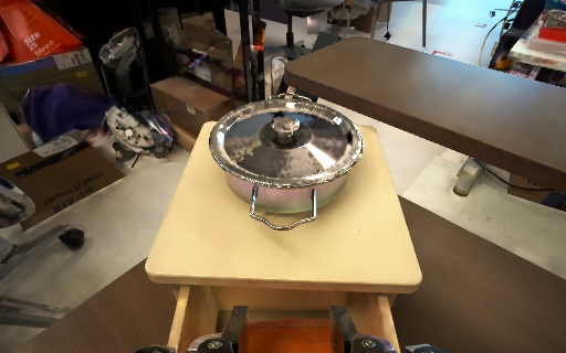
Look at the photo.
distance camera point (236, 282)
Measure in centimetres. 16.9 cm from the camera.
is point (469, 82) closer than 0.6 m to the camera Yes
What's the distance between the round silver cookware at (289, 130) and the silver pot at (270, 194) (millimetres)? It's about 43 mm.
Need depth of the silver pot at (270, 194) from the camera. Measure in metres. I'd estimate 0.184 m.
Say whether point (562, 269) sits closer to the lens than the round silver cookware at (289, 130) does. No
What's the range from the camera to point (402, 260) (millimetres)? Close to 174 mm.
